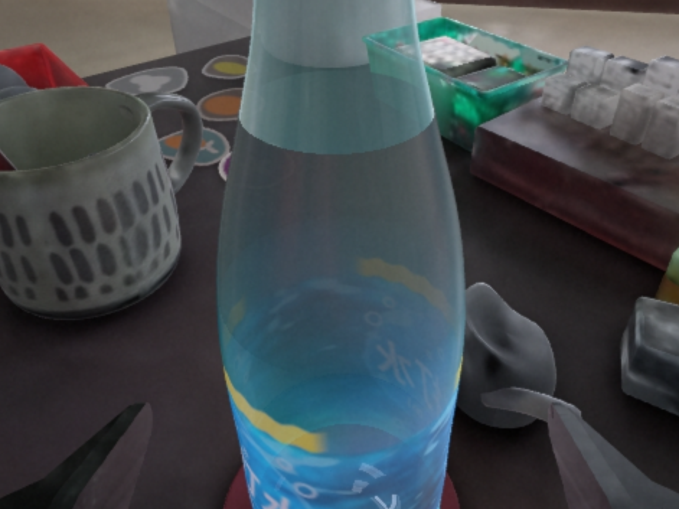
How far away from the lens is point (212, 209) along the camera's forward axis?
0.402 meters

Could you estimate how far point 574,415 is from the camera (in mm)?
122

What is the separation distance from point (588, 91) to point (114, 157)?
299 millimetres

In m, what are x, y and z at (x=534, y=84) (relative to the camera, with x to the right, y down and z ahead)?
(0.142, -0.124, 0.436)

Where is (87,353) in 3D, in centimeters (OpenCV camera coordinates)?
(-12.5, 4.9, 30.4)

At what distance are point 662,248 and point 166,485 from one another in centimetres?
28.3

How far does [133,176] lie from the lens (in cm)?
29.4

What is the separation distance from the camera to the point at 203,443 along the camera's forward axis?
0.858 feet

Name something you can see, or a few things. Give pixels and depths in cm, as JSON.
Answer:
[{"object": "grey green patterned mug", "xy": [58, 245], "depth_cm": 28.6}, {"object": "water bottle", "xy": [338, 229], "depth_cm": 11.7}, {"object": "small dark grey block", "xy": [678, 365], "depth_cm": 25.1}]

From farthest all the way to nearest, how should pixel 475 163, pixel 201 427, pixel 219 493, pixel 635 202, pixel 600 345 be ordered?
1. pixel 475 163
2. pixel 635 202
3. pixel 600 345
4. pixel 201 427
5. pixel 219 493

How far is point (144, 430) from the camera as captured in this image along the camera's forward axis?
0.129 meters

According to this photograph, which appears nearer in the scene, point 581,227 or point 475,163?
point 581,227

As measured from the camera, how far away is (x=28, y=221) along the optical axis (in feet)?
0.911

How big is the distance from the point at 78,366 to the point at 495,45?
397 millimetres

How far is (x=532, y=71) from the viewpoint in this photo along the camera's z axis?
0.473 m

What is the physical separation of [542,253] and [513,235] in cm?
2.2

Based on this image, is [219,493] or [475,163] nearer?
[219,493]

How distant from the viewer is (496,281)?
1.113ft
